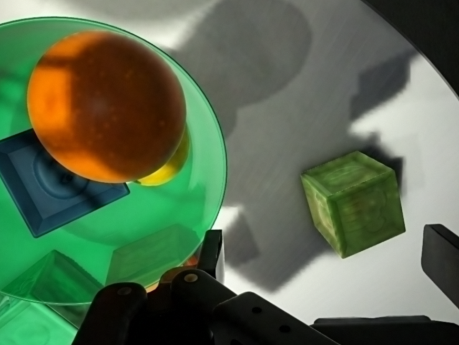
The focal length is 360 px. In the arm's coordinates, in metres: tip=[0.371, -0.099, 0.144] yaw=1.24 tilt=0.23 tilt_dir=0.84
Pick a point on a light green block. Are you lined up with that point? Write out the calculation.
Light green block: pixel (349, 208)
Where the gripper would land: (252, 155)
Gap right in the picture: about 0.059 m
Gap up in the picture: about -0.030 m
Picture right, in the arm's axes = (cos(yaw), sin(yaw)) = (cos(1.24), sin(1.24)) = (0.325, 0.946)
Picture up, in the arm's axes = (-sin(yaw), cos(yaw)) = (-0.946, 0.325)
Move = gap right * picture right + gap up * picture up = 0.059 * (0.325, 0.946) + (-0.030) * (-0.946, 0.325) = (0.048, 0.046) m
New position = tip + move = (0.371, -0.099) + (0.048, 0.046) = (0.419, -0.053) m
Distance to move = sqrt(0.048^2 + 0.046^2) = 0.066 m
Lined up (within 0.02 m)? 0.066 >= 0.02, so no
